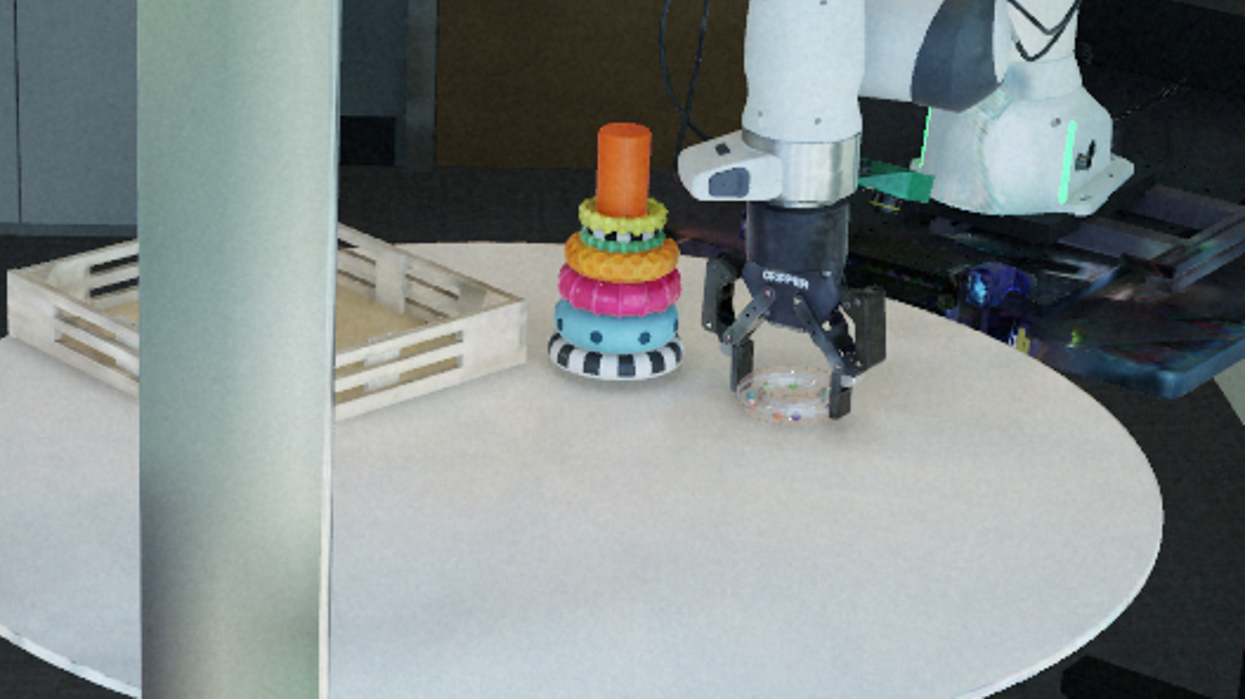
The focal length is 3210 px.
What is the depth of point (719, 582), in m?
2.15
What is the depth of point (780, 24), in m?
2.29
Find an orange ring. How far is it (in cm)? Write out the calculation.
Location: (608, 270)
Opposite edges: (565, 255), (677, 261)
Size in the image = sqrt((677 - 565)**2 + (261 - 255)**2) = 112 px
Actual size ~ 8.7 cm
Depth = focal length * actual size / size in the image = 3210 * 8.7 / 112 = 249.3 cm
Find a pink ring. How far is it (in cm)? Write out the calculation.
Location: (631, 301)
Opposite edges: (557, 288), (679, 296)
Size in the image = sqrt((679 - 557)**2 + (296 - 288)**2) = 122 px
Actual size ~ 9.4 cm
Depth = focal length * actual size / size in the image = 3210 * 9.4 / 122 = 247.3 cm
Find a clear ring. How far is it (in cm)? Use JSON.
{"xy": [806, 409], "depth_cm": 238.7}
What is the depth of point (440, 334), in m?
2.44
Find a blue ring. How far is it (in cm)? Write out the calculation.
Location: (605, 336)
Opposite edges: (555, 323), (677, 331)
Size in the image = sqrt((677 - 555)**2 + (331 - 323)**2) = 122 px
Actual size ~ 9.5 cm
Depth = focal length * actual size / size in the image = 3210 * 9.5 / 122 = 250.0 cm
